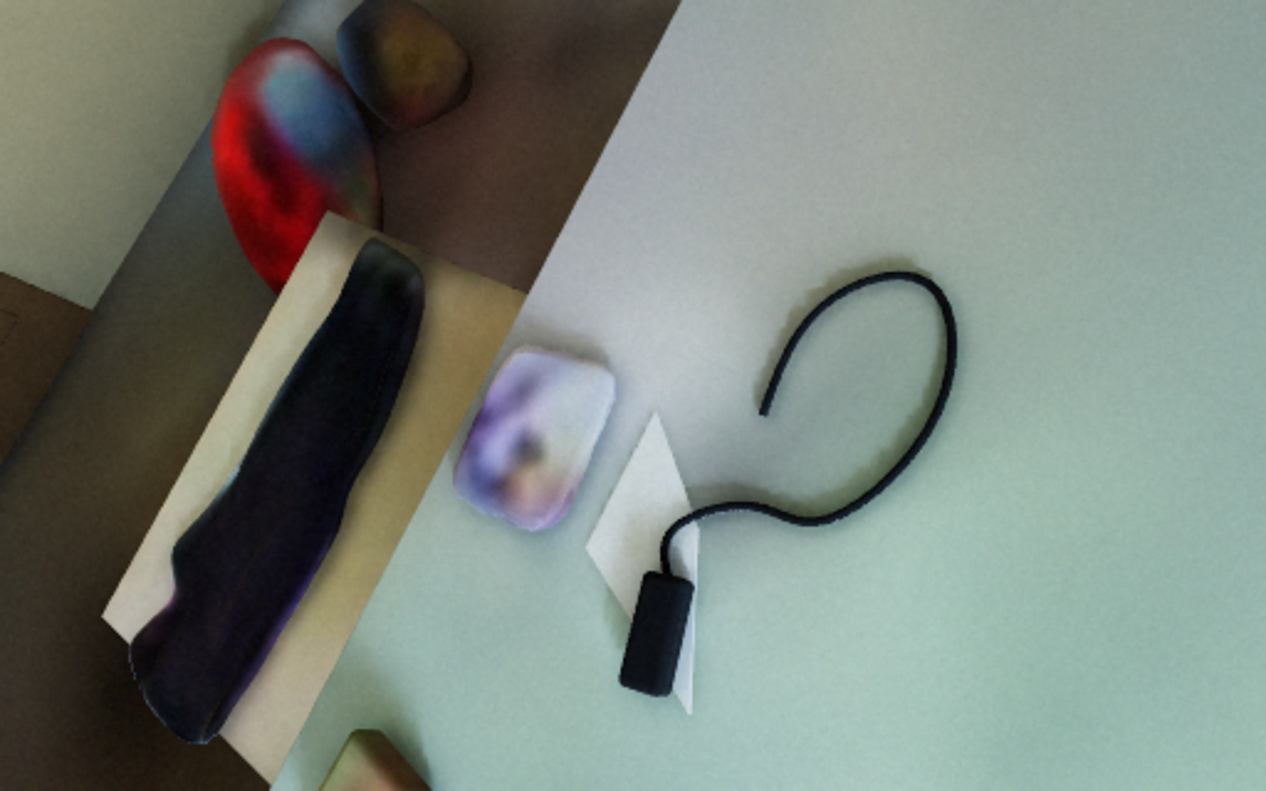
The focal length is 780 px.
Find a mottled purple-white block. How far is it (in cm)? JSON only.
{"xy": [500, 468], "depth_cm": 57.2}
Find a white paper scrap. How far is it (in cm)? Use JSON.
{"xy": [639, 547], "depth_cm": 51.3}
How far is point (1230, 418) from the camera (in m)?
0.390
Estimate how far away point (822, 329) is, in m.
0.510
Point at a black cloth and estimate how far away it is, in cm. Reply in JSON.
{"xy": [246, 525], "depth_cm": 92.1}
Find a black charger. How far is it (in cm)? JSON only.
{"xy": [666, 619], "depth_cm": 46.3}
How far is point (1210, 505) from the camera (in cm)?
38.1
